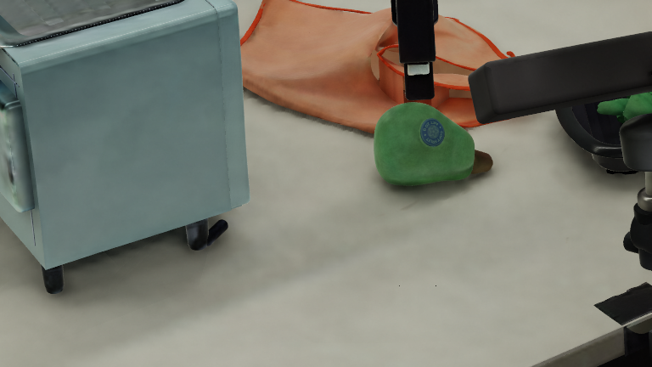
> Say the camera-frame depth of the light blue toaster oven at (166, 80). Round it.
6 feet.
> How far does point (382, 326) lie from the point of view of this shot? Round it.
6 feet.
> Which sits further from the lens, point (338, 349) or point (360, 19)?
Point (360, 19).
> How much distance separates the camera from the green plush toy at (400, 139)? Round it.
7 feet.
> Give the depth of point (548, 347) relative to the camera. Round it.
6 feet.
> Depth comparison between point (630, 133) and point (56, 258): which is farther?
Point (56, 258).
